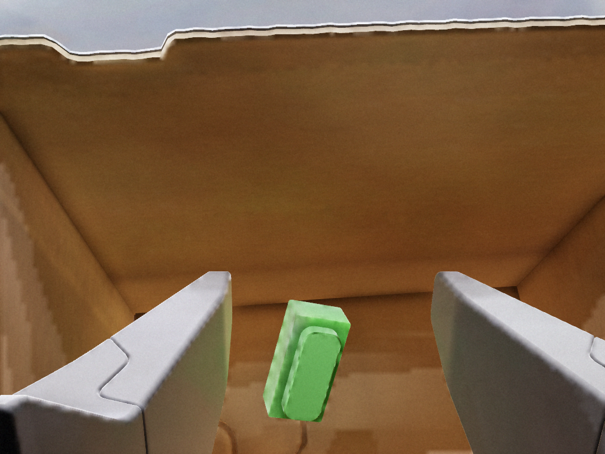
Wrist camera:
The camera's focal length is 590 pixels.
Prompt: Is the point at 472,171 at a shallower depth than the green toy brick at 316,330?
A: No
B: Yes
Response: A

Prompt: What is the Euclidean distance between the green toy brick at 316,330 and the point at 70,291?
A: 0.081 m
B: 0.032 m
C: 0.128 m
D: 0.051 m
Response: A

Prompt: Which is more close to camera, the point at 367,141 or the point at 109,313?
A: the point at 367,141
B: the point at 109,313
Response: A

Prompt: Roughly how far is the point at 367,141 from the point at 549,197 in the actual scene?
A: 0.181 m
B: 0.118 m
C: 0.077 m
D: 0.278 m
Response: C

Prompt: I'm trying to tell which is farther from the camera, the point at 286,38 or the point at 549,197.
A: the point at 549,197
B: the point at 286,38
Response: A

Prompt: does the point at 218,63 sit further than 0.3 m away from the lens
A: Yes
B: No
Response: B

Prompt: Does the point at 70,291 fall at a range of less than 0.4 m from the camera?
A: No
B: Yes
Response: B

